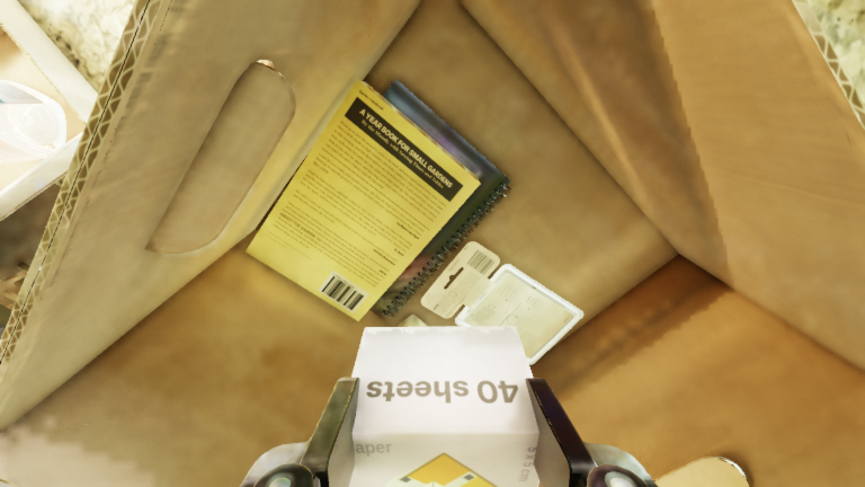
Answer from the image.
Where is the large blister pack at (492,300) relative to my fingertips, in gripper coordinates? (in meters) Right: 0.066m, then down: 0.056m, then forward: 0.262m
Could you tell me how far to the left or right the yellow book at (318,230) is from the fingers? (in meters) Left: 0.116m
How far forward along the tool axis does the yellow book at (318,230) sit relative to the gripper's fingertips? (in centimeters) 21.8cm
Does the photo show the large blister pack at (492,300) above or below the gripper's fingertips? Above
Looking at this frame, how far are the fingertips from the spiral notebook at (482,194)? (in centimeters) 25.5cm
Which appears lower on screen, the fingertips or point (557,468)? Point (557,468)
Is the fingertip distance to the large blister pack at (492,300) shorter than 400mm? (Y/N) Y
